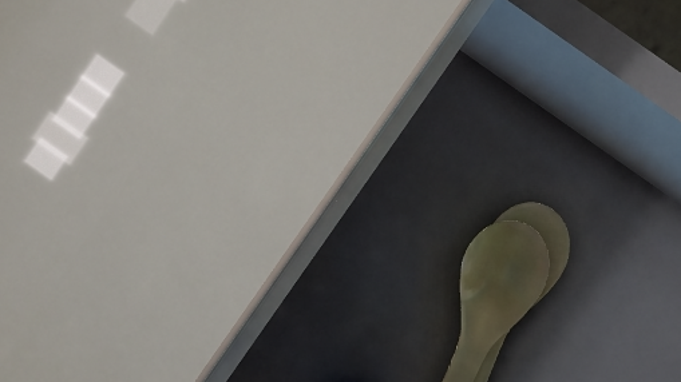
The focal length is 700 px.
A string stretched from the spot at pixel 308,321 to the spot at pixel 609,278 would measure 137mm.
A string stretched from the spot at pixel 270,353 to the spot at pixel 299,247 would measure 185mm.
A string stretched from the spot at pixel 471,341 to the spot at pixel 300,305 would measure 80mm.
